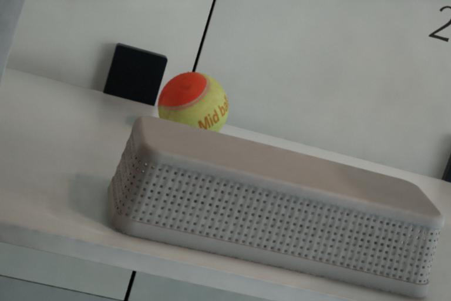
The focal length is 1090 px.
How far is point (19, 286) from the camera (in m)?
1.156
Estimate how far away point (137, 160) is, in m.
0.751
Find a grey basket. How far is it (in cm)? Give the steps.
Position in the image: (336, 204)
Opposite edges: (116, 169), (435, 247)
Apparent size = sqrt((435 - 116)**2 + (247 - 169)**2) = 328 px
True size ~ 23.9 cm
Distance from the camera = focal length * true size / apparent size = 1090 * 23.9 / 328 = 79.4 cm
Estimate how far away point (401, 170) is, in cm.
117.8
